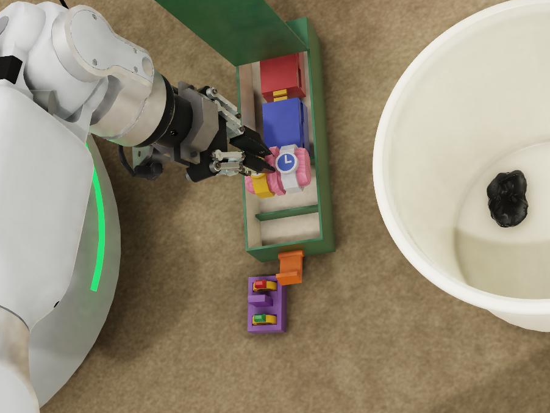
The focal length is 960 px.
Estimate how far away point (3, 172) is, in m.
0.66
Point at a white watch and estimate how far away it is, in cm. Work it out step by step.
Location: (283, 165)
Endpoints: (285, 145), (292, 193)
Span in pixels = sqrt((292 - 285)**2 + (193 - 145)**2) = 49 px
True span ~ 5.1 cm
Distance from the camera = focal length * true span / span in pixels = 960 * 5.1 / 49 = 99.9 cm
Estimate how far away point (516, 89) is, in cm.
90.5
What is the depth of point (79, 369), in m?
1.16
